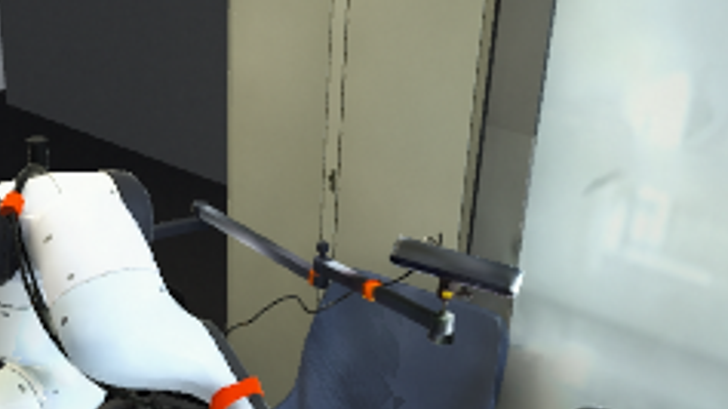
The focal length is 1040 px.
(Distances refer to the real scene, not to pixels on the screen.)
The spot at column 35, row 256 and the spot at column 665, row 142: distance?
1.70 meters
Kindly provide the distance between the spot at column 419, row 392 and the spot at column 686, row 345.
0.66 meters
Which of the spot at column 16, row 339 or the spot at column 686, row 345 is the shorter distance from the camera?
the spot at column 16, row 339
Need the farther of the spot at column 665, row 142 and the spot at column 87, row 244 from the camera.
the spot at column 665, row 142
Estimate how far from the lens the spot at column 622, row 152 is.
2.43 meters
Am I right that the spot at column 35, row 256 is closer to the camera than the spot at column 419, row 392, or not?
yes
